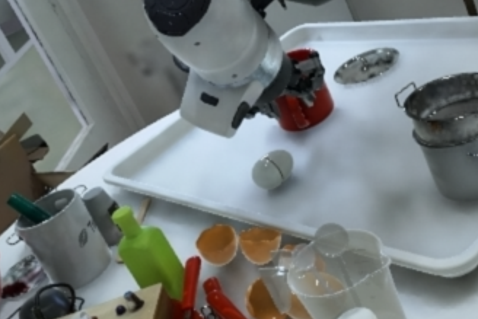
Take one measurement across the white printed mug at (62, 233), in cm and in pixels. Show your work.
Real size ≈ 12.7 cm
Edges: (39, 198), (94, 280)
Apparent size = sqrt((94 - 39)^2 + (280 - 198)^2) = 99 px
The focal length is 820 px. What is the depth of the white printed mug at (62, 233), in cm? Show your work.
Distance = focal length * real size / apparent size = 820 * 12.7 / 99 = 105.2 cm
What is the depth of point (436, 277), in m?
0.730
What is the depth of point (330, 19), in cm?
275.8
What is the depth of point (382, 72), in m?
1.135
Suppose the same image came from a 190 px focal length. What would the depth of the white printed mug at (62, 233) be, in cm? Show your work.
Distance = focal length * real size / apparent size = 190 * 12.7 / 99 = 24.4 cm
